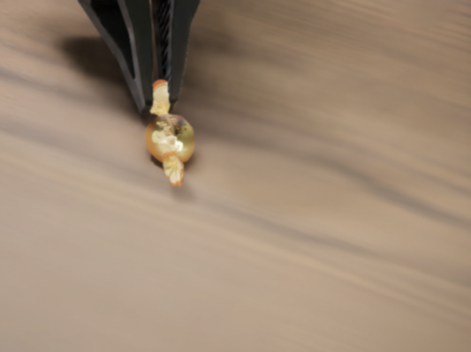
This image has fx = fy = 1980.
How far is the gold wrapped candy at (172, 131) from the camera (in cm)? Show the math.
Physical size ≈ 2.0 cm
Edges: (146, 145), (188, 123)
Apparent size = sqrt((188 - 146)^2 + (145 - 123)^2) = 47 px
Distance = focal length * physical size / apparent size = 1980 * 2.0 / 47 = 84.3 cm
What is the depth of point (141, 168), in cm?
83.7
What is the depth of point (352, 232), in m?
0.814
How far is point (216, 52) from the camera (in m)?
0.929
